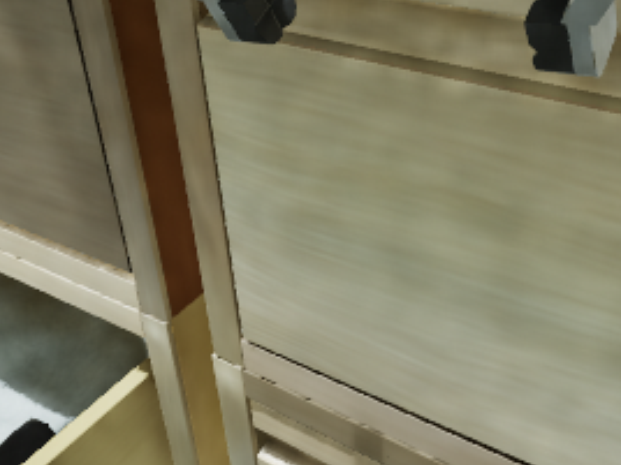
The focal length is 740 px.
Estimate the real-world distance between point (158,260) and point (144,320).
2 inches
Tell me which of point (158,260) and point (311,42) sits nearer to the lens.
Point (311,42)
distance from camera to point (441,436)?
13 inches
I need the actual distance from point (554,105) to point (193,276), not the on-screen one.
10 inches
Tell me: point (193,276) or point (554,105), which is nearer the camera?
Point (554,105)
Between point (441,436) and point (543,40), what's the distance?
8 inches
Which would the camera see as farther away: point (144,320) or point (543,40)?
Point (144,320)
